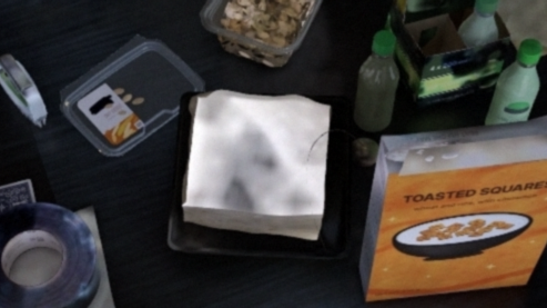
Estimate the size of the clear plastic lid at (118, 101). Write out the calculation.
Real size ~ 17.2 cm
Edge pixels: (79, 131), (180, 57)
Size in the image = sqrt((180 - 79)**2 + (131 - 57)**2) = 125 px
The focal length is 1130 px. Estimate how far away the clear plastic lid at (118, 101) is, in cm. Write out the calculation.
Depth = focal length * real size / size in the image = 1130 * 17.2 / 125 = 155.5 cm
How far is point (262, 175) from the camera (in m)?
1.337
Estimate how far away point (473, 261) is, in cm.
127.5
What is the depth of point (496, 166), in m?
1.091
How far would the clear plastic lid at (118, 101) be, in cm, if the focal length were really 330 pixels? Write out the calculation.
Depth = focal length * real size / size in the image = 330 * 17.2 / 125 = 45.4 cm
